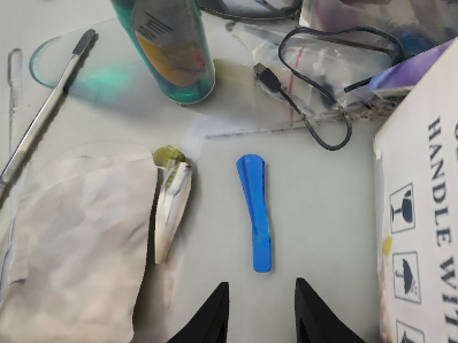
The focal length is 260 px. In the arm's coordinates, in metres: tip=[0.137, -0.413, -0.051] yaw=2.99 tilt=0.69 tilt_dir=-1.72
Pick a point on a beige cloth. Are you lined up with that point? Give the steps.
Beige cloth: pixel (85, 274)
Where the gripper would land if it went straight down: (261, 284)
Gap right in the image ~ -0.093 m
Gap up in the image ~ 0.004 m
Image right, in the arm's axes = (cos(yaw), sin(yaw)) = (cos(2.99), sin(2.99)) = (-0.989, 0.151)
Image up, in the arm's axes = (-sin(yaw), cos(yaw)) = (-0.151, -0.989)
Move = gap right * image right + gap up * image up = -0.093 * (-0.989, 0.151) + 0.004 * (-0.151, -0.989) = (0.091, -0.018) m
Goal = tip + move = (0.137, -0.413) + (0.091, -0.018) = (0.228, -0.431) m
Length of the move = sqrt(0.091**2 + (-0.018)**2) = 0.093 m
Lined up (within 0.02 m)? 0.093 >= 0.02, so no
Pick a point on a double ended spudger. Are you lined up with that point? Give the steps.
Double ended spudger: pixel (20, 151)
Where the gripper would land if it went straight down: (261, 284)
Gap right in the image ~ -0.151 m
Gap up in the image ~ 0.076 m
Image right, in the arm's axes = (cos(yaw), sin(yaw)) = (cos(2.99), sin(2.99)) = (-0.989, 0.151)
Image up, in the arm's axes = (-sin(yaw), cos(yaw)) = (-0.151, -0.989)
Move = gap right * image right + gap up * image up = -0.151 * (-0.989, 0.151) + 0.076 * (-0.151, -0.989) = (0.138, -0.098) m
Goal = tip + move = (0.137, -0.413) + (0.138, -0.098) = (0.275, -0.511) m
Length of the move = sqrt(0.138**2 + (-0.098)**2) = 0.169 m
Lined up (within 0.02 m)? 0.169 >= 0.02, so no
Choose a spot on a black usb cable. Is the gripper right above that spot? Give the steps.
Black usb cable: pixel (267, 81)
Where the gripper would land if it went straight down: (261, 284)
Gap right in the image ~ 0.001 m
Gap up in the image ~ 0.130 m
Image right, in the arm's axes = (cos(yaw), sin(yaw)) = (cos(2.99), sin(2.99)) = (-0.989, 0.151)
Image up, in the arm's axes = (-sin(yaw), cos(yaw)) = (-0.151, -0.989)
Move = gap right * image right + gap up * image up = 0.001 * (-0.989, 0.151) + 0.130 * (-0.151, -0.989) = (-0.021, -0.128) m
Goal = tip + move = (0.137, -0.413) + (-0.021, -0.128) = (0.116, -0.541) m
Length of the move = sqrt((-0.021)**2 + (-0.128)**2) = 0.130 m
Lined up (within 0.02 m)? 0.130 >= 0.02, so no
